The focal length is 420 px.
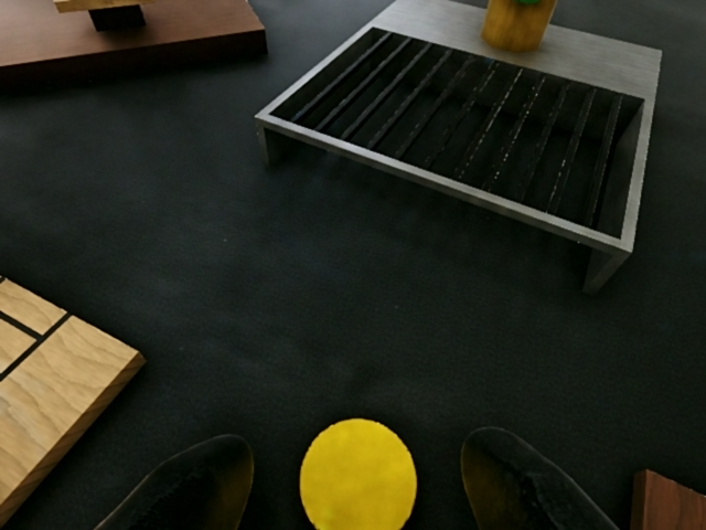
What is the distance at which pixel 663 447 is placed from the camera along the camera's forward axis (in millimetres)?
119

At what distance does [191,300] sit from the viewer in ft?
0.472

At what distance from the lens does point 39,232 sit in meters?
0.161

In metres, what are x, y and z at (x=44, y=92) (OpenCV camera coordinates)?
(-0.162, -0.091, 0.220)

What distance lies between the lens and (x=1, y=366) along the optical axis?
119 mm

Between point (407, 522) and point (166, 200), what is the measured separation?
0.480 feet

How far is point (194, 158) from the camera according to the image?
0.191 metres

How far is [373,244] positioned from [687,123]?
0.192 metres

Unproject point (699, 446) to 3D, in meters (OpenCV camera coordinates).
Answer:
(0.099, 0.052, 0.120)

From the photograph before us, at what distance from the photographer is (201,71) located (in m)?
0.238

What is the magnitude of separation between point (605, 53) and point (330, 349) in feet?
0.676

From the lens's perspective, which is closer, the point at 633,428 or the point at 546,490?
the point at 546,490

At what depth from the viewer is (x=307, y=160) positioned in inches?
7.57

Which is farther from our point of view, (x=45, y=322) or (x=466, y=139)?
(x=466, y=139)

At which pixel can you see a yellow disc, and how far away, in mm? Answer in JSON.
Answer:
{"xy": [339, 469], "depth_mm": 108}

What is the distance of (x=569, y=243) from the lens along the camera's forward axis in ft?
0.545

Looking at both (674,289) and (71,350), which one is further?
(674,289)

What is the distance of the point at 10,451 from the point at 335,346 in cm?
8.9

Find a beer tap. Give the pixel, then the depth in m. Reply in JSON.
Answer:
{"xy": [436, 45], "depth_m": 0.214}
